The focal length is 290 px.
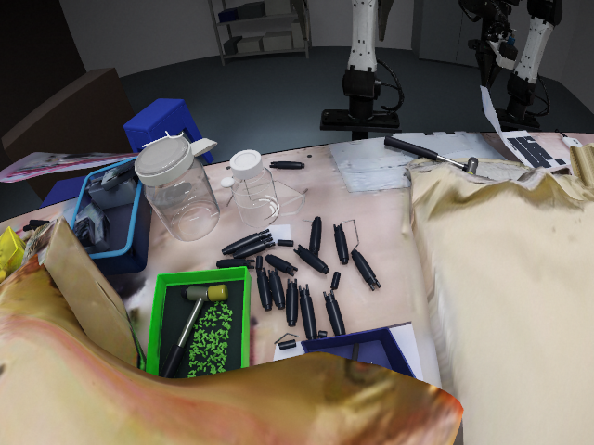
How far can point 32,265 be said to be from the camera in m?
0.239

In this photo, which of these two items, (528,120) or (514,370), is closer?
(514,370)

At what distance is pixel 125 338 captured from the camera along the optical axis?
32.9 centimetres

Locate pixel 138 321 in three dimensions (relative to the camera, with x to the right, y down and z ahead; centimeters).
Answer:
(-26.1, 16.3, 40.6)

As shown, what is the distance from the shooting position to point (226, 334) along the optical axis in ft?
1.251

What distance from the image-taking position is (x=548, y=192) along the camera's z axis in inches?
13.14

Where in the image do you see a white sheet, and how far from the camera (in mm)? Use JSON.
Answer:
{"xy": [528, 146], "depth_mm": 599}

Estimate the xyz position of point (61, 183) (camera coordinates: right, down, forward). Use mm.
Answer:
(-1132, -190, 1053)

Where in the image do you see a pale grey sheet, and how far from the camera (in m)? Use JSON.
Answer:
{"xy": [388, 165], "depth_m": 0.580}

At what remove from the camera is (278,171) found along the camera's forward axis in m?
0.600

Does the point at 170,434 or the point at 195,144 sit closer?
the point at 170,434

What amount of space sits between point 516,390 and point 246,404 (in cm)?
29.7

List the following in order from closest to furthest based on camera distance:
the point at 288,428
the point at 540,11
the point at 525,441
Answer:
the point at 288,428 < the point at 525,441 < the point at 540,11

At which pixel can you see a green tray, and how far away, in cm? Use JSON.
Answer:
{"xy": [170, 320], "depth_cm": 40.2}

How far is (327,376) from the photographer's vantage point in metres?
0.201

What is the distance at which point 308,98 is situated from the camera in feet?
7.121

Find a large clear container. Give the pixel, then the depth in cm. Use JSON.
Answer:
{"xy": [175, 186], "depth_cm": 40.5}

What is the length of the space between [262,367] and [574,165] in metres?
0.637

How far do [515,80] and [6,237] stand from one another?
1492 mm

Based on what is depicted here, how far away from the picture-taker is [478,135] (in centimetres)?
63.5

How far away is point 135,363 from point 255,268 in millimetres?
237
